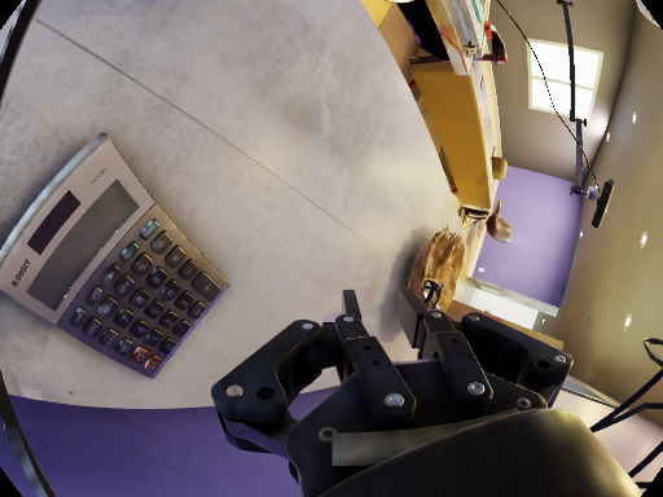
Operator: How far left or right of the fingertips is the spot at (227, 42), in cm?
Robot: 9.8 cm left, more or less.
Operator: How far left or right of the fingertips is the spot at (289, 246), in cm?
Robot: 6.5 cm left, more or less.
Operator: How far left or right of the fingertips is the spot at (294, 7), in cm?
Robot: 5.8 cm left, more or less.
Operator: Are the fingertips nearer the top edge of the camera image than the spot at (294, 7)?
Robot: No.
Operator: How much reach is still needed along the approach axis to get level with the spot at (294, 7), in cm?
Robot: Estimated 5.0 cm.
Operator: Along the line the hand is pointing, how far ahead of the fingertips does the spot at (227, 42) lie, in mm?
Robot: Still 15 mm.
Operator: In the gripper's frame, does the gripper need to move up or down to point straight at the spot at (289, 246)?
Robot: Shift up.
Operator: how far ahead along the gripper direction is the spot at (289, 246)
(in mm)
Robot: Approximately 85 mm.
